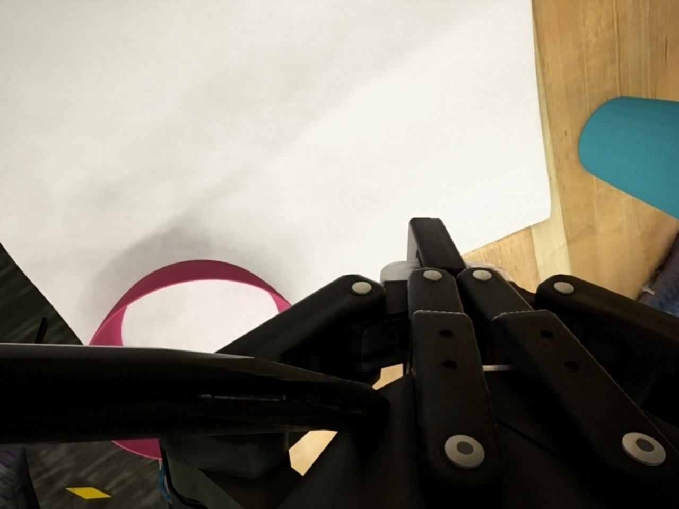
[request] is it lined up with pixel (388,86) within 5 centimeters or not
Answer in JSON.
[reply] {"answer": true}
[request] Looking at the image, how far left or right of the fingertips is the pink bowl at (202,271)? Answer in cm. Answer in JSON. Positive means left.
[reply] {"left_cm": 9.5}
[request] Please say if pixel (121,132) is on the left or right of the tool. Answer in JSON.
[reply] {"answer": "left"}
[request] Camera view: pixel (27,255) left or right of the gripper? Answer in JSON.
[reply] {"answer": "left"}
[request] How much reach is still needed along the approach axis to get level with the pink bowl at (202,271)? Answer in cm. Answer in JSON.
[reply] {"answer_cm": 6.8}
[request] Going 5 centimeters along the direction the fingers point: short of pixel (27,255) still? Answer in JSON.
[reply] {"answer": true}
